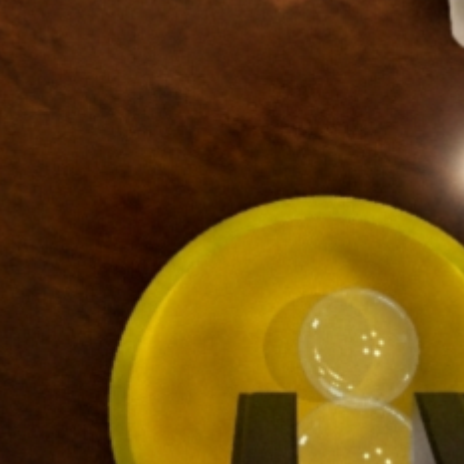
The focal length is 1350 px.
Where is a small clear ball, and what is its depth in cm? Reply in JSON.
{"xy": [333, 349], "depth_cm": 21.1}
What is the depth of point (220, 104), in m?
0.219
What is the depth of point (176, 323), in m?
0.211
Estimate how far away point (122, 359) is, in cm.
18.6
